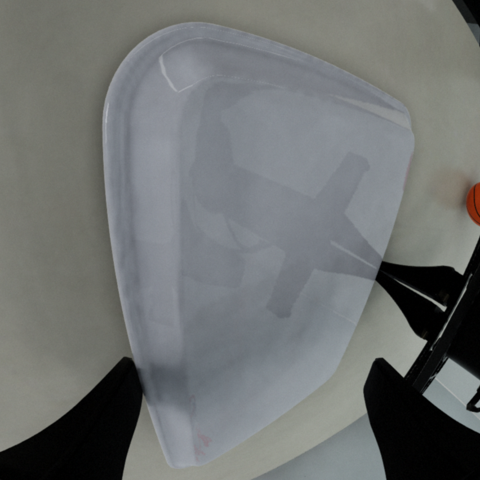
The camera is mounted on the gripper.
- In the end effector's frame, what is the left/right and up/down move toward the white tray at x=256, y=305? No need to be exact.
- 0 centimeters right, 3 centimeters up
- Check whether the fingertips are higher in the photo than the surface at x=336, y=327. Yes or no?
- No
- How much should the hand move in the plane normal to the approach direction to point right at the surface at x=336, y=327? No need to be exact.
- 6 centimeters right, 3 centimeters down
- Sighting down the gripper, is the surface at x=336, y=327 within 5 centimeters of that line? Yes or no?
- No
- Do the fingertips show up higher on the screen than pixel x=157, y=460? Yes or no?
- Yes
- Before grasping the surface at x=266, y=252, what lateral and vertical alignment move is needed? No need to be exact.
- 0 centimeters right, 5 centimeters up
